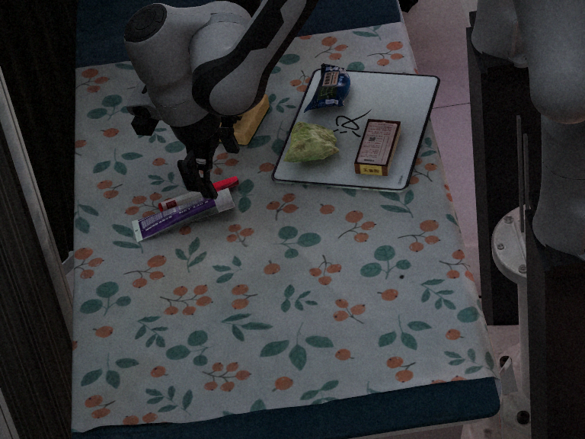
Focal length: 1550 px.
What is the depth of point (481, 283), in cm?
321.4
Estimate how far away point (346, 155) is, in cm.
256.4
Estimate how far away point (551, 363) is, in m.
2.463
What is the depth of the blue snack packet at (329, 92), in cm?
280.0
